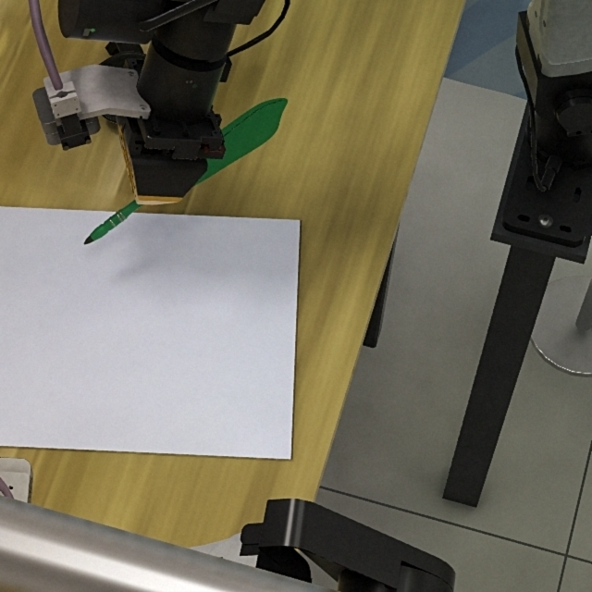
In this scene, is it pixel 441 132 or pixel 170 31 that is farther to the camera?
pixel 441 132

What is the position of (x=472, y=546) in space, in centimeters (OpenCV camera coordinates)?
(20.6, 29.2, 223.0)

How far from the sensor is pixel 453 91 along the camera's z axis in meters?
2.54

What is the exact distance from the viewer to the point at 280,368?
1.50 m

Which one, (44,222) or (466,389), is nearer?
(44,222)

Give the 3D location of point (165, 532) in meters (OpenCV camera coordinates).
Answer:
(-0.098, 0.177, 1.434)

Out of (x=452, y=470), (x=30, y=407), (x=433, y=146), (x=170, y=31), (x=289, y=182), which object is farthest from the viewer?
(x=433, y=146)

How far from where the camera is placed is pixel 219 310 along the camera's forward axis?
1.52 metres

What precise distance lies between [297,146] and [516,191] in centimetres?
18.7

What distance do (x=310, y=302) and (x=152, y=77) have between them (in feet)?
0.82

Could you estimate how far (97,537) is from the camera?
0.40 meters

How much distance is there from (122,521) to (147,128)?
296 mm

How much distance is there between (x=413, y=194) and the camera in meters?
2.46

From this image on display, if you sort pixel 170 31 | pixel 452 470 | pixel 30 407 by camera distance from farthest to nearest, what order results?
pixel 452 470, pixel 30 407, pixel 170 31

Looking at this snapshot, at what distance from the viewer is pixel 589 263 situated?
2.42 meters

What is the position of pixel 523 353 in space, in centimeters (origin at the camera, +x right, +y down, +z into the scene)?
(22.7, 5.8, 190.6)

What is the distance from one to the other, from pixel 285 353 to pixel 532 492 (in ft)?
2.73

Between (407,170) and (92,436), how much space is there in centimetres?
35.4

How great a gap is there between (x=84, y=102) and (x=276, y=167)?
0.25 metres

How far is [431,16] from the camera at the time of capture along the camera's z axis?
1677mm

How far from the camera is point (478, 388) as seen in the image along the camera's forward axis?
199.6cm

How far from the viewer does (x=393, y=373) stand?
233.5 cm
